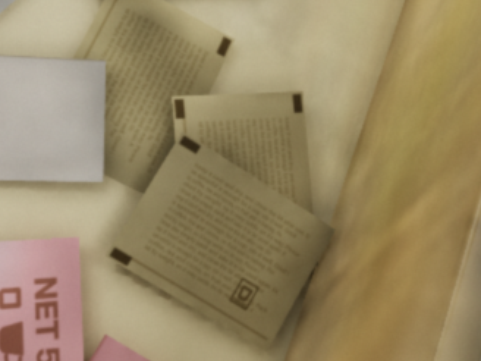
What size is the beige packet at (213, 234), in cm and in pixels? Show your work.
Physical size ≈ 6.2 cm
Opposite edges: (143, 193), (302, 287)
Size in pixels = √((302 - 143)² + (287 - 193)²) = 185 px
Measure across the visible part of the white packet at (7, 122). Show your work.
Physical size ≈ 3.9 cm
Opposite edges: (6, 180), (9, 55)
Size in pixels = √((9 - 6)² + (180 - 55)²) = 125 px
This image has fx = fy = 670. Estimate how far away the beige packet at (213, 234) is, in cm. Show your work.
Distance = focal length × physical size / size in pixels = 670 × 6.2 / 185 = 22.5 cm
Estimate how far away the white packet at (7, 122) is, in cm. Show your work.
Distance = focal length × physical size / size in pixels = 670 × 3.9 / 125 = 20.9 cm
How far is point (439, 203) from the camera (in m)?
0.172
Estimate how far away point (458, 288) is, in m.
0.152
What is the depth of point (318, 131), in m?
0.237
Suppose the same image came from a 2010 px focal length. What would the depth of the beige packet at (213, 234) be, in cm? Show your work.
Distance = focal length × physical size / size in pixels = 2010 × 6.2 / 185 = 67.4 cm
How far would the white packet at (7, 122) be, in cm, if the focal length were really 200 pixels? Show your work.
Distance = focal length × physical size / size in pixels = 200 × 3.9 / 125 = 6.2 cm
